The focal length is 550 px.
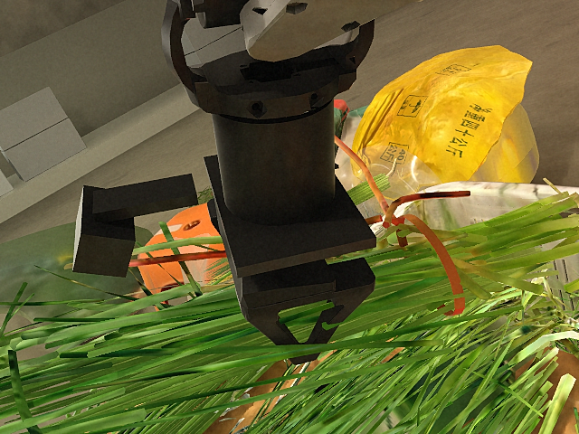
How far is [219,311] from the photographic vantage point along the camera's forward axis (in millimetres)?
304

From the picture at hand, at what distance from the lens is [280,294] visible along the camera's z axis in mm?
257

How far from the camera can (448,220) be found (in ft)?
2.54

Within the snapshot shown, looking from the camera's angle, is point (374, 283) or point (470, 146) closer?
point (374, 283)

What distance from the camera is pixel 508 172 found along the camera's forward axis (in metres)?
1.20

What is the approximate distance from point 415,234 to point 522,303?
0.39m

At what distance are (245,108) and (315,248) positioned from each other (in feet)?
0.23

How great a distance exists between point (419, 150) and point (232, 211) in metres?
0.84

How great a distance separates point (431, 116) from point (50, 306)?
4.117ft

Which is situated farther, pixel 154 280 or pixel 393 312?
pixel 154 280

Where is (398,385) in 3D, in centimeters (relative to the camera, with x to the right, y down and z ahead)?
(7.3, 11.3, 36.9)

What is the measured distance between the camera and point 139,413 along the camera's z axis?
0.25 meters

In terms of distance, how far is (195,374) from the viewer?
1.004ft

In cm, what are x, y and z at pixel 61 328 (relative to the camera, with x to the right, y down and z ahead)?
(-12.4, 6.1, 30.1)

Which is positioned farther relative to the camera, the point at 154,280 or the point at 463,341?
the point at 154,280

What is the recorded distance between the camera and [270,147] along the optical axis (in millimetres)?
237

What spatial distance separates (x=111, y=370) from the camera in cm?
31.9

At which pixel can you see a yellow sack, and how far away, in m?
(415, 119), 1.102 m
